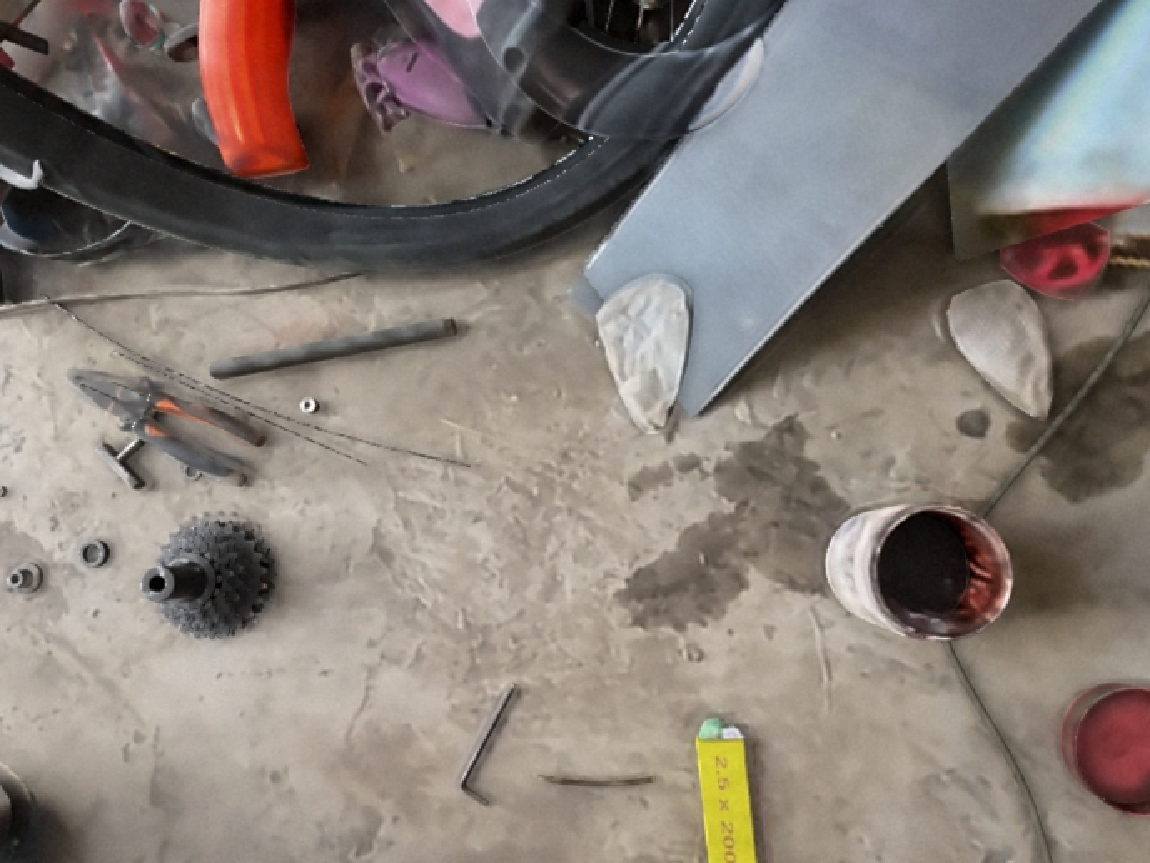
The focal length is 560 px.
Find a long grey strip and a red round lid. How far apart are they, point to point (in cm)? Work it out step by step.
Long grey strip: at (832, 74), depth ≈ 39.2 cm
Red round lid: at (1114, 746), depth ≈ 45.5 cm
Difference across the image ≈ 56.0 cm
Depth difference = 45.5 - 39.2 = 6.3 cm
Straight-line distance = √(difference across the image² + depth difference²) = √(56.0² + 6.3²) = 56.4 cm
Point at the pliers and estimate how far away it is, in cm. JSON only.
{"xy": [129, 404], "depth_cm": 50.6}
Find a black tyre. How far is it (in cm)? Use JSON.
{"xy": [119, 177], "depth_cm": 39.1}
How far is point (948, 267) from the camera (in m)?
0.498
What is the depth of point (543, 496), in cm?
49.5
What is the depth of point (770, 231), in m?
0.434
